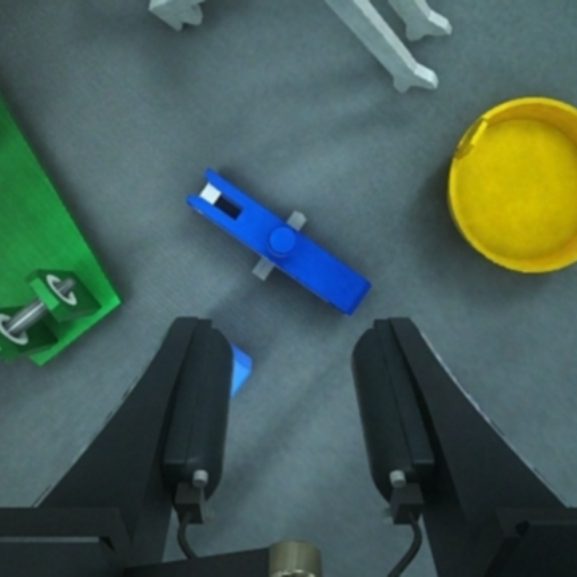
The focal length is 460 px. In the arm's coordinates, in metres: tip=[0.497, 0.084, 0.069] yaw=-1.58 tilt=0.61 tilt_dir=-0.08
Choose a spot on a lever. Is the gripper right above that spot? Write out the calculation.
Lever: pixel (257, 235)
Going straight down, the gripper lands at: (275, 316)
Error right in the picture ≈ -0.010 m
Error up in the picture ≈ 0.042 m
Picture right, in the arm's axes = (cos(yaw), sin(yaw)) = (cos(-1.58), sin(-1.58)) = (-0.009, -1.000)
Picture up, in the arm's axes = (-sin(yaw), cos(yaw)) = (1.000, -0.009)
Move = error right × picture right + error up × picture up = -0.010 × (-0.009, -1.000) + 0.042 × (1.000, -0.009) = (0.042, 0.010) m
Target = tip + move = (0.497, 0.084) + (0.042, 0.010) = (0.539, 0.094) m
Distance to move = √(0.042² + 0.010²) = 0.043 m
Lined up (within 0.02 m)? 0.043 ≥ 0.02, so no
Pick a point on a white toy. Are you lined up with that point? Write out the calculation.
White toy: pixel (392, 60)
Going straight down, the gripper lands at: (275, 316)
Error right in the picture ≈ 0.054 m
Error up in the picture ≈ 0.125 m
Picture right, in the arm's axes = (cos(yaw), sin(yaw)) = (cos(-1.58), sin(-1.58)) = (-0.009, -1.000)
Picture up, in the arm's axes = (-sin(yaw), cos(yaw)) = (1.000, -0.009)
Move = error right × picture right + error up × picture up = 0.054 × (-0.009, -1.000) + 0.125 × (1.000, -0.009) = (0.125, -0.055) m
Target = tip + move = (0.497, 0.084) + (0.125, -0.055) = (0.622, 0.029) m
Distance to move = √(0.125² + (-0.055)²) = 0.137 m
Lined up (within 0.02 m)? 0.137 ≥ 0.02, so no
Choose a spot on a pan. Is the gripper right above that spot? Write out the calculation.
Pan: pixel (532, 182)
Going straight down, the gripper lands at: (275, 316)
Error right in the picture ≈ 0.135 m
Error up in the picture ≈ 0.071 m
Picture right, in the arm's axes = (cos(yaw), sin(yaw)) = (cos(-1.58), sin(-1.58)) = (-0.009, -1.000)
Picture up, in the arm's axes = (-sin(yaw), cos(yaw)) = (1.000, -0.009)
Move = error right × picture right + error up × picture up = 0.135 × (-0.009, -1.000) + 0.071 × (1.000, -0.009) = (0.070, -0.136) m
Target = tip + move = (0.497, 0.084) + (0.070, -0.136) = (0.567, -0.052) m
Distance to move = √(0.070² + (-0.136)²) = 0.153 m
Lined up (within 0.02 m)? 0.153 ≥ 0.02, so no
